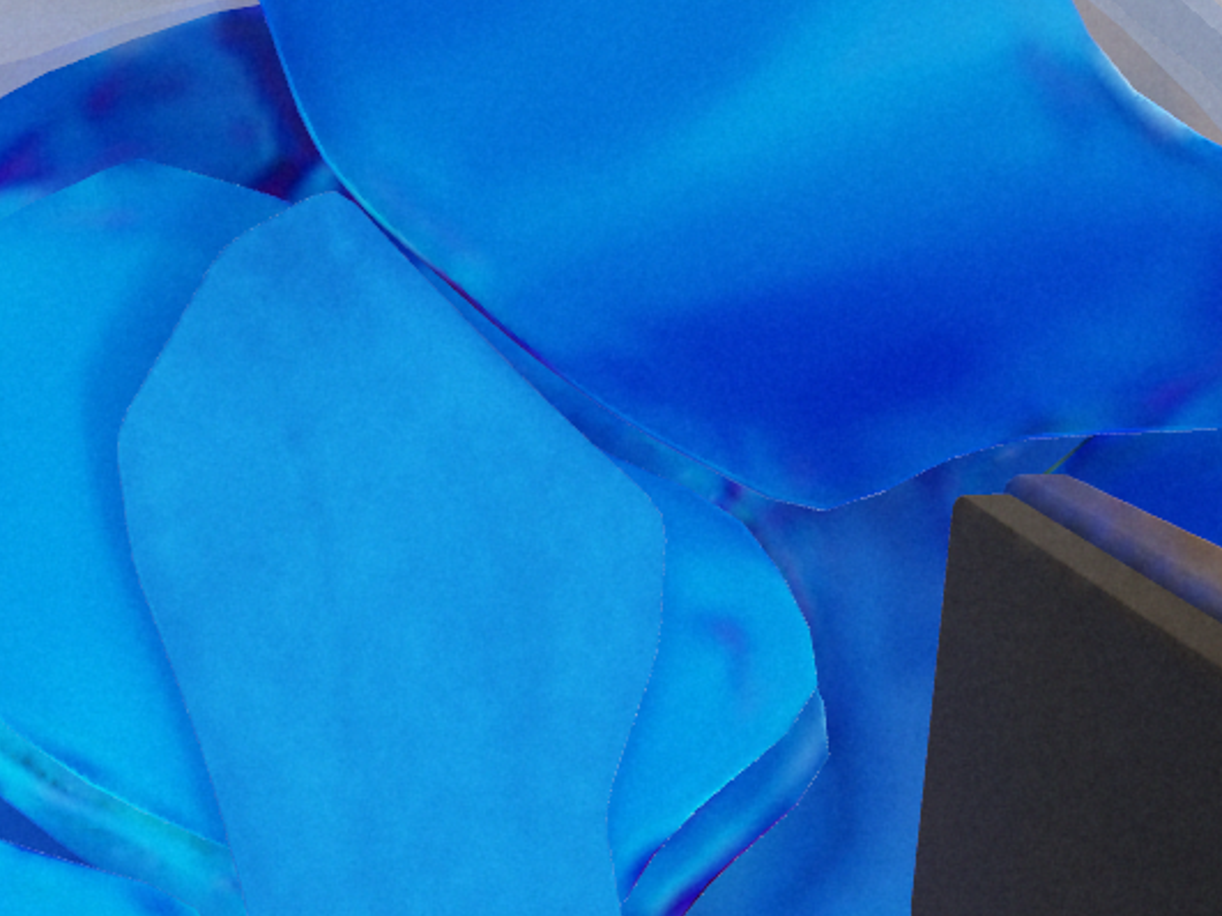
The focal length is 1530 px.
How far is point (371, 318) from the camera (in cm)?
16.9
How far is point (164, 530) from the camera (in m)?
0.17
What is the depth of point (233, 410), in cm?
17.0
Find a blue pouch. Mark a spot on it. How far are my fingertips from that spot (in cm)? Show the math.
Where the fingertips would meet: at (404, 725), depth ≈ 9.4 cm
Blue pouch: at (304, 475), depth ≈ 16.9 cm
Ahead = object depth − fingertip depth = 16.9 − 9.4 = 7.5 cm
Right of the fingertips ≈ -1.0 cm
Down from the fingertips ≈ -2.3 cm
Straight-line distance = √(ahead² + right² + down²) = √(7.5² + (-1.0)² + (-2.3)²) = 7.9 cm
